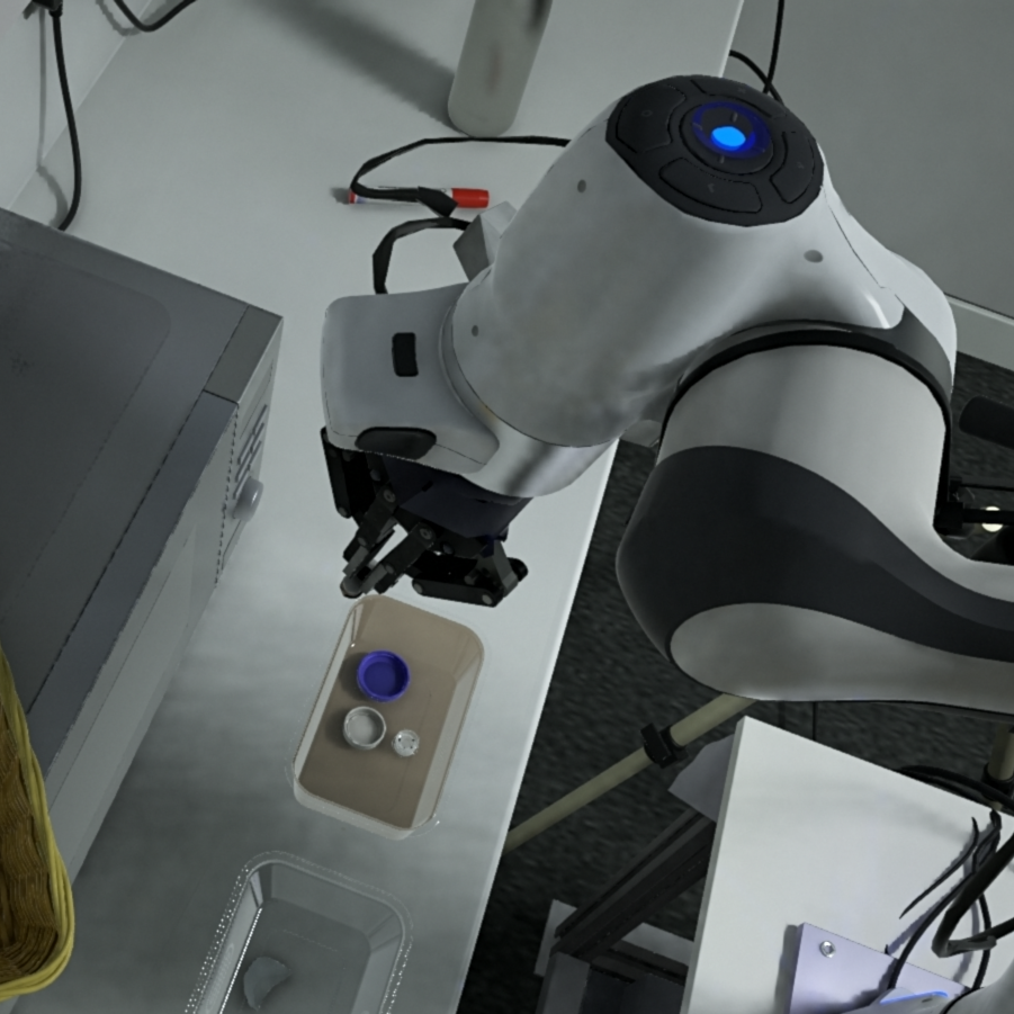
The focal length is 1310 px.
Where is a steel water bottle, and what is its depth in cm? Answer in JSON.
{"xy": [496, 98], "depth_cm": 124.8}
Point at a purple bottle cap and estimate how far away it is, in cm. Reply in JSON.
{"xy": [375, 671], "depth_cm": 98.7}
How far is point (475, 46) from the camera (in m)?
1.214
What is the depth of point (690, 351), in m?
0.465
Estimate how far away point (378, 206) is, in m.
1.233
